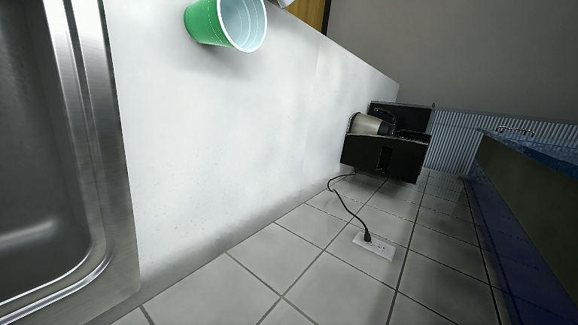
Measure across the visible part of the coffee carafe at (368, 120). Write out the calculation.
Actual size: about 20.5 cm
Endpoints: (353, 119), (395, 122)
Size in the image = sqrt((395 - 353)^2 + (122 - 119)^2) = 42 px
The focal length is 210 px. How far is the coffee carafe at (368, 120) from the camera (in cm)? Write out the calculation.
Depth = focal length * actual size / size in the image = 210 * 20.5 / 42 = 102.5 cm
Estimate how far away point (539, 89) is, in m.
1.34
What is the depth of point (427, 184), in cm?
128.0
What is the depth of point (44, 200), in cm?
35.3
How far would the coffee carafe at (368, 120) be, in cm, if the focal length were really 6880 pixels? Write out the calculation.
Depth = focal length * actual size / size in the image = 6880 * 20.5 / 42 = 3358.1 cm
